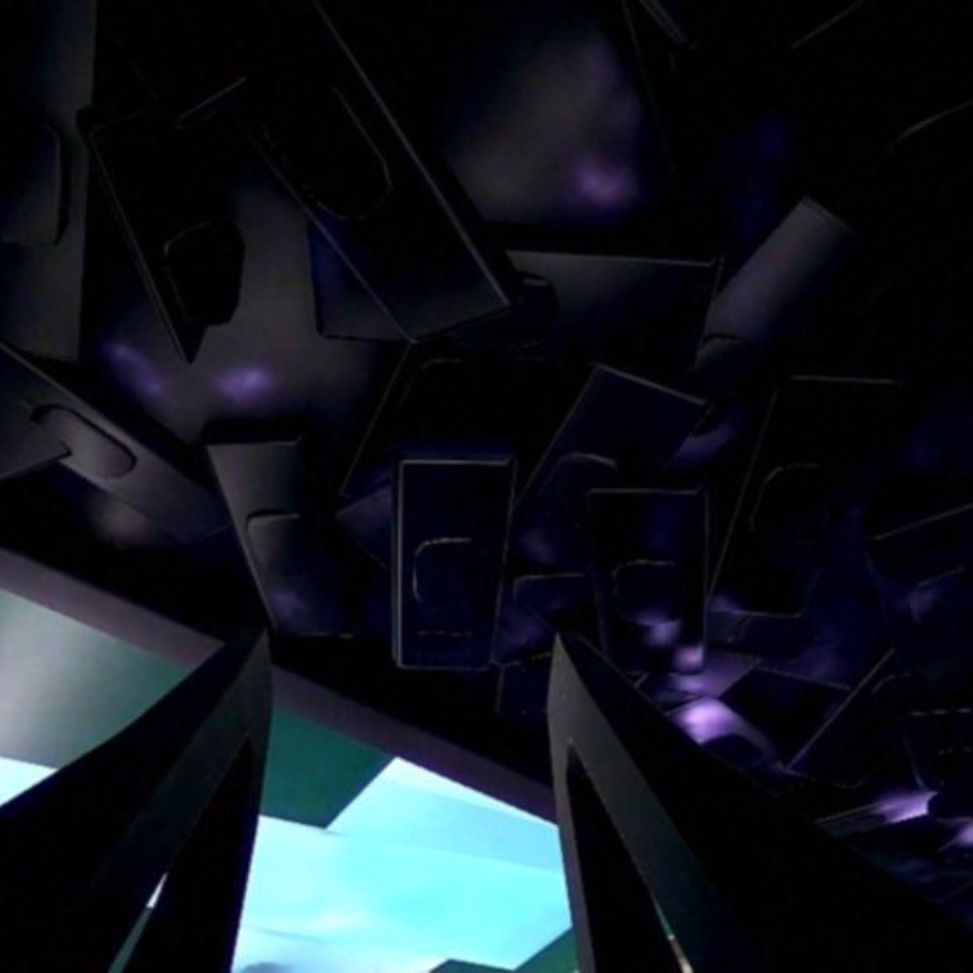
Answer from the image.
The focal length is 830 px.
Q: How much is the distance from the black block at (478, 472) to the pale blue strip at (431, 906)? I need it in cm.
A: 24.7 cm
Q: How wide does the black block at (478, 472) measure? I need it in cm.
A: 1.6 cm
Q: How far back from the lens is the pale blue strip at (431, 906)? I need it in cm.
A: 29.9 cm
